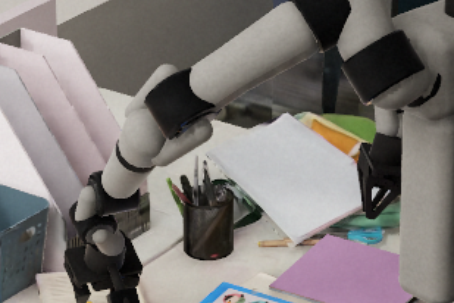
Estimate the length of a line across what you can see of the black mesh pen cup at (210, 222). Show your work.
True size ≈ 8.0 cm
Opposite edges: (182, 222), (233, 223)
Size in pixels = √((233 − 182)² + (223 − 222)²) = 51 px
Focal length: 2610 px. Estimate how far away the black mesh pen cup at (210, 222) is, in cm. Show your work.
Distance from the camera = focal length × true size / size in pixels = 2610 × 8.0 / 51 = 409.4 cm
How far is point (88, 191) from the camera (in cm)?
366.6
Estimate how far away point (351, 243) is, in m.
4.09
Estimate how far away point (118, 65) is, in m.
4.90
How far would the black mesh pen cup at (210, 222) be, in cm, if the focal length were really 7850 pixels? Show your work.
Distance from the camera = focal length × true size / size in pixels = 7850 × 8.0 / 51 = 1231.4 cm
